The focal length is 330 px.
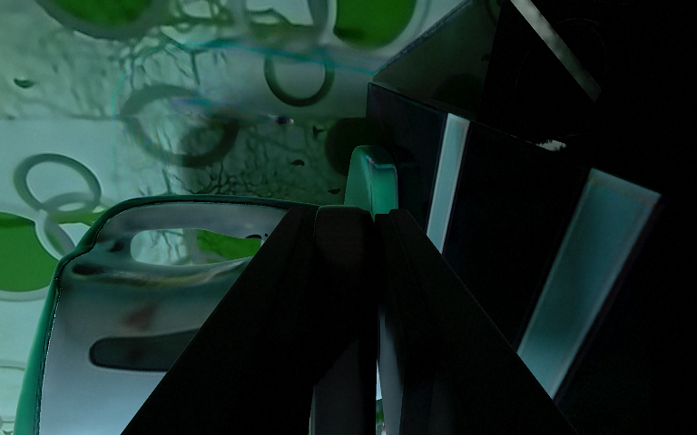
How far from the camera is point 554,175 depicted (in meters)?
0.125

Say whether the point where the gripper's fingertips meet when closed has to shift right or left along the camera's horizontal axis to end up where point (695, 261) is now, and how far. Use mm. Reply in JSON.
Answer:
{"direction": "right", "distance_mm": 90}

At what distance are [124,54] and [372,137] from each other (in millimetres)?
218

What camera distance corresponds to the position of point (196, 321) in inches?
8.33

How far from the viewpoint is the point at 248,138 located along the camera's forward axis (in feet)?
1.062

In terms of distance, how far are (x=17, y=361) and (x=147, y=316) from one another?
0.316 metres

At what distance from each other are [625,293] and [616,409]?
0.040 metres

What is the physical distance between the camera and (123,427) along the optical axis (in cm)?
19.4

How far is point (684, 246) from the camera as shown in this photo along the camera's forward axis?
8.8 cm

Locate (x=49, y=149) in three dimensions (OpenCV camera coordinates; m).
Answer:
(-0.259, -0.059, 0.288)

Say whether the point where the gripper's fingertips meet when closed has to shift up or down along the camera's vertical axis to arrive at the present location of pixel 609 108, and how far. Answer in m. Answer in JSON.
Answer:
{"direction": "up", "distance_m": 0.068}

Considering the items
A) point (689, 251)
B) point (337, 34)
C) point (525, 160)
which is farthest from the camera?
point (337, 34)

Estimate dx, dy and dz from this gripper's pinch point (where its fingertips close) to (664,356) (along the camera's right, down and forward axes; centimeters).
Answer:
(9.0, 3.0, 2.0)

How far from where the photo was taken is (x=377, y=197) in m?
0.264

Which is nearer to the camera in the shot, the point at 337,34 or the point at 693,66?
the point at 693,66

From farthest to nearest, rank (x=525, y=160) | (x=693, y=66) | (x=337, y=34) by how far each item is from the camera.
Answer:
1. (x=337, y=34)
2. (x=693, y=66)
3. (x=525, y=160)

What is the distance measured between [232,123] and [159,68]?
7.1 centimetres

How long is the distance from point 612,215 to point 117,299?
0.848 ft

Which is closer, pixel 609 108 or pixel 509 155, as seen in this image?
pixel 509 155

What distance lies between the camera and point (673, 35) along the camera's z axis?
18.5 centimetres

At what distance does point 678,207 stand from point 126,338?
0.259 meters

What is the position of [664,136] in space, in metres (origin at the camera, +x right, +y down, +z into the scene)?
(0.184, -0.047, 0.193)

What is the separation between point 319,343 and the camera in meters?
0.054

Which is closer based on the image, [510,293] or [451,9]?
[510,293]

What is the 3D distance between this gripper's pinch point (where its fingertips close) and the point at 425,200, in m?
0.163

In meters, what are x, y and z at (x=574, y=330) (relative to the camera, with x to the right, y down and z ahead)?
(0.083, 0.042, 0.122)

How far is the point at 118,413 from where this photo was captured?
19.2 cm
